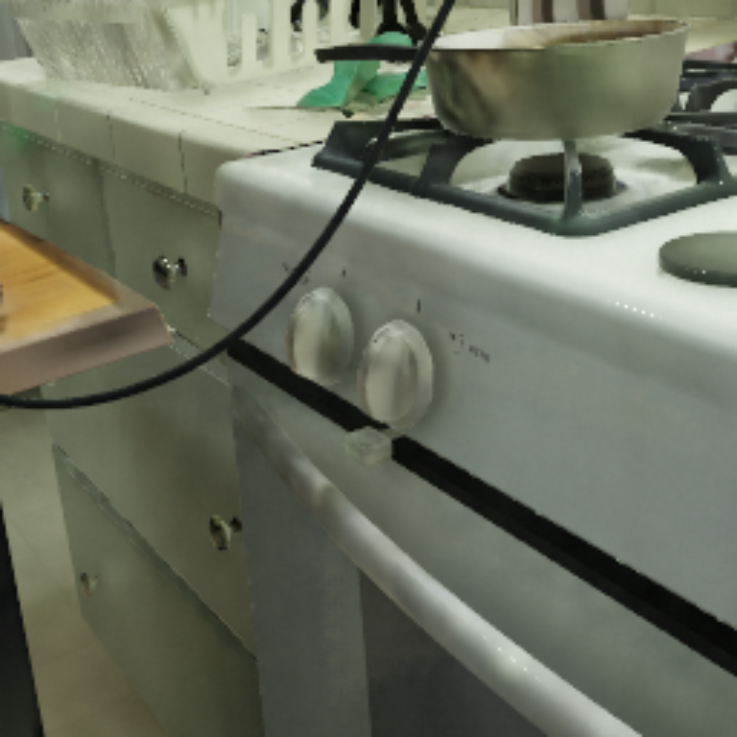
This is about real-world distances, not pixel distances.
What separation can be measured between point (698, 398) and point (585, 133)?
0.757 feet

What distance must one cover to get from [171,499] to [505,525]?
27.23 inches

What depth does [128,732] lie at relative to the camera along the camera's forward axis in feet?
5.371

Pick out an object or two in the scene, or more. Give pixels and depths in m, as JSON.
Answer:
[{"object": "white dish drying rack", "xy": [73, 27], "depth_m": 1.076}]

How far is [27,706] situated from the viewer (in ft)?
3.372

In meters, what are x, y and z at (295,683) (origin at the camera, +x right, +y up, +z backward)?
(-0.054, -0.220, -0.842)

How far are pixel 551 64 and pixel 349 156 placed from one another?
0.586ft

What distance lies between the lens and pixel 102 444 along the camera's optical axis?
1.358 metres

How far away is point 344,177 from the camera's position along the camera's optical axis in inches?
28.26

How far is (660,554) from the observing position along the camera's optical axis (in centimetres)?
46.6

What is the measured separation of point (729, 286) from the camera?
476mm

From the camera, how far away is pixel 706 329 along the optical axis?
0.439 m

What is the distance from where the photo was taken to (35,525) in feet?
7.085

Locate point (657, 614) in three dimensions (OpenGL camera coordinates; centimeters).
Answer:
(11.8, -9.8, -48.5)
